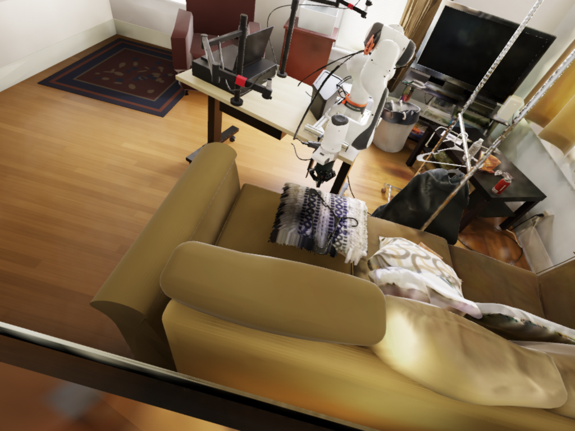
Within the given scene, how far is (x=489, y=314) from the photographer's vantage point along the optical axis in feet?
3.896

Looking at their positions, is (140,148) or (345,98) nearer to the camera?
(345,98)

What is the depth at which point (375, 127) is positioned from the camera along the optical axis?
1.247m

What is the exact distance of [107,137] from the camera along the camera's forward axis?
248.3 centimetres

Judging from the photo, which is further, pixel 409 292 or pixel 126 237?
pixel 126 237

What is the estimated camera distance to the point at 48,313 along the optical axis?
1527 millimetres

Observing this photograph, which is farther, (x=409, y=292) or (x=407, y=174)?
(x=407, y=174)

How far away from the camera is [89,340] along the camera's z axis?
1.481 m

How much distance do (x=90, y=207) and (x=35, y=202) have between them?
1.068ft

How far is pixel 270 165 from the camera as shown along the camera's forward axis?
8.614ft

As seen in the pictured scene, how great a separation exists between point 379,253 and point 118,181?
1.909 metres

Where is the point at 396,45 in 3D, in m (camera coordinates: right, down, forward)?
(0.422, -0.658, 1.167)

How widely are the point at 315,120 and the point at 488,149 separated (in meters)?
0.927

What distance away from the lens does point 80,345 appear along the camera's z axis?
131.5 cm

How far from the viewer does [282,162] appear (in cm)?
268.8

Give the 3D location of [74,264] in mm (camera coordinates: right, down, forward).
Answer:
(-1216, 277, 1723)

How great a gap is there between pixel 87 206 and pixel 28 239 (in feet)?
1.192
